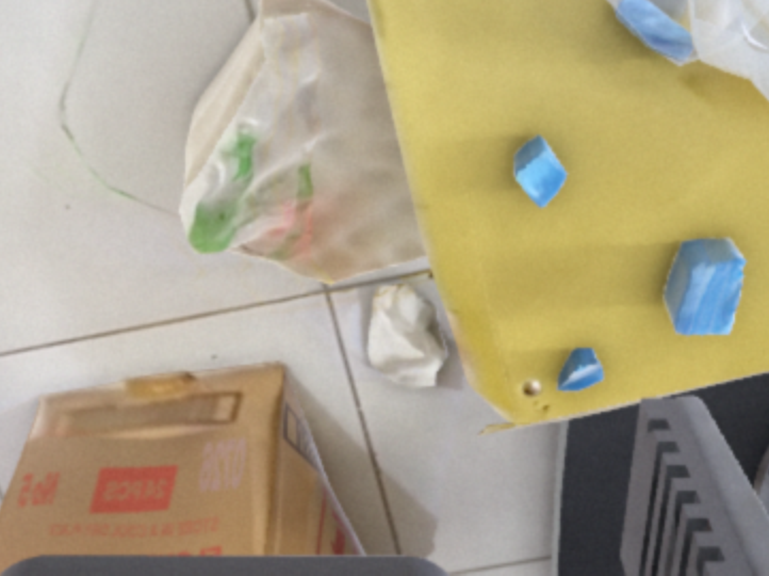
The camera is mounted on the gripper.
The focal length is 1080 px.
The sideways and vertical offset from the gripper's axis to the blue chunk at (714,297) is 6.6 inches right and 6.5 inches down.
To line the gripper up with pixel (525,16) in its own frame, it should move 3.0 inches right and 1.6 inches down.
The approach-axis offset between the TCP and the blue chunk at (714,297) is 12.6 inches.
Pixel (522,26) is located 14.2 inches from the end effector's fingertips.
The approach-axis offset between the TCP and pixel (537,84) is 13.7 inches.
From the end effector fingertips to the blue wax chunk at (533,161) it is 13.8 inches.
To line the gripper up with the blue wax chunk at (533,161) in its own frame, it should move 3.2 inches right and 3.9 inches down.
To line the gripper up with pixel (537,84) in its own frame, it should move 3.3 inches right and 2.9 inches down.
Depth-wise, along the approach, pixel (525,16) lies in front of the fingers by 13.7 inches.
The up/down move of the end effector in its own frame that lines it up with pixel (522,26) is 1.8 inches down.
